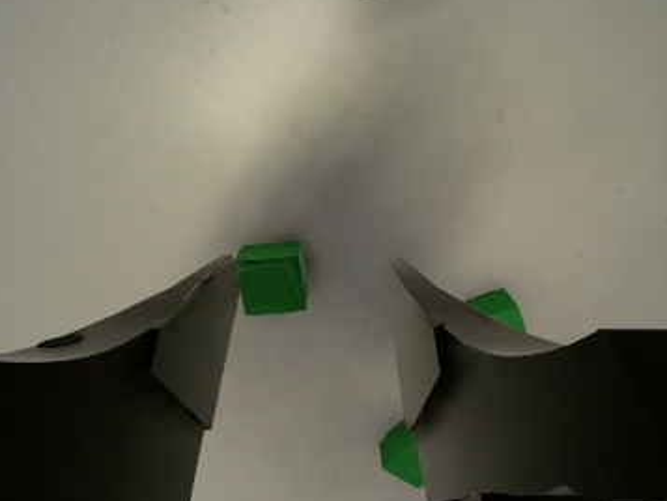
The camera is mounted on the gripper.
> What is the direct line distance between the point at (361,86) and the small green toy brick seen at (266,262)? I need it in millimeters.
94
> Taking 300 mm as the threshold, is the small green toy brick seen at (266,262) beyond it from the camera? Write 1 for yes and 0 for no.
0
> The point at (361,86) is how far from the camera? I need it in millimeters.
181
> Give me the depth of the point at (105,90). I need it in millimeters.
182
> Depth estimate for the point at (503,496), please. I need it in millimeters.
70
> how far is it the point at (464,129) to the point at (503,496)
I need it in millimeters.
160
